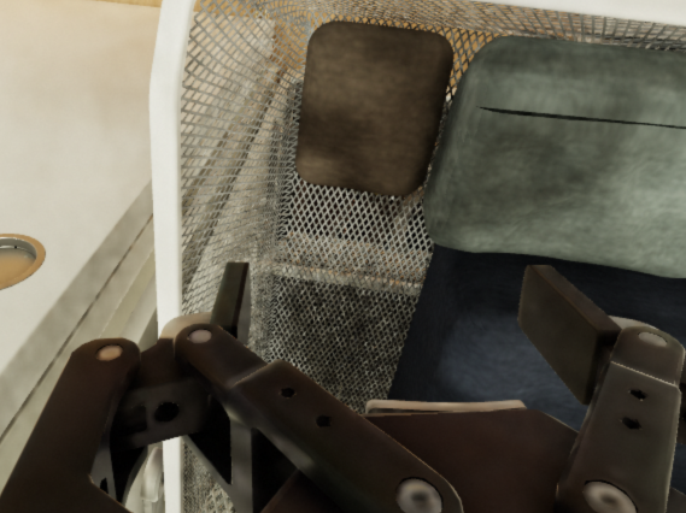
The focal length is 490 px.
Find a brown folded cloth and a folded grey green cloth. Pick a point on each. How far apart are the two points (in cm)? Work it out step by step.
Brown folded cloth: at (393, 119), depth: about 29.6 cm
Folded grey green cloth: at (586, 190), depth: about 27.2 cm
Difference across the image: about 11.1 cm
Depth difference = 29.6 - 27.2 = 2.4 cm
Distance = sqrt(difference across the image^2 + depth difference^2) = sqrt(11.1^2 + 2.4^2) = 11.4 cm
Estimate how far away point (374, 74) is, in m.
0.286
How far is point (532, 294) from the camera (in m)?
0.146
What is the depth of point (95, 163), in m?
0.439
